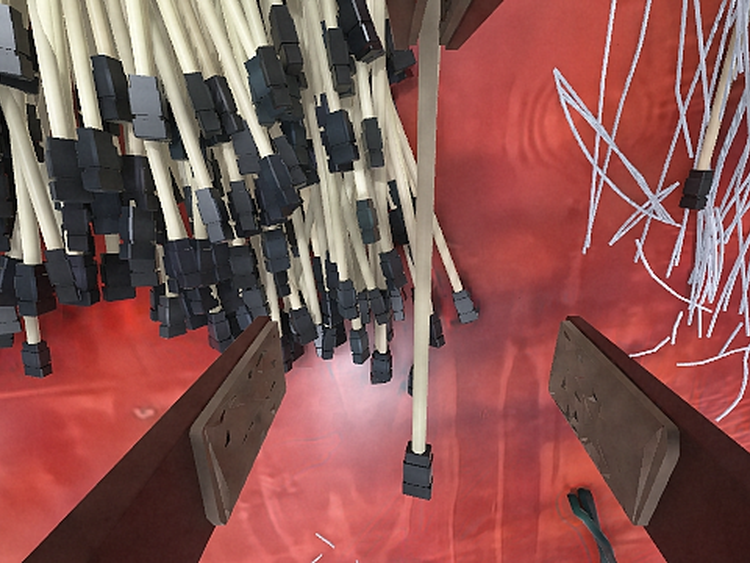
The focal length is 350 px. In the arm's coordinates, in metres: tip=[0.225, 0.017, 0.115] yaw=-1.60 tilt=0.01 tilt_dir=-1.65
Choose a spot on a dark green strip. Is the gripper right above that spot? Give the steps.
Dark green strip: pixel (592, 521)
Where the gripper would land: (414, 327)
Offset right in the image ≈ 0.153 m
Offset up in the image ≈ -0.228 m
Image right, in the arm's axes = (cos(yaw), sin(yaw)) = (cos(-1.60), sin(-1.60)) = (-0.029, -1.000)
Image up, in the arm's axes = (-sin(yaw), cos(yaw)) = (1.000, -0.029)
Move = offset right · image right + offset up · image up = 0.153 · (-0.029, -1.000) + (-0.228) · (1.000, -0.029) = (-0.232, -0.146) m
Goal = tip + move = (0.225, 0.017) + (-0.232, -0.146) = (-0.007, -0.129) m
Length of the move = √((-0.232)² + (-0.146)²) = 0.274 m
Lined up (within 0.02 m)? 0.274 ≥ 0.02, so no
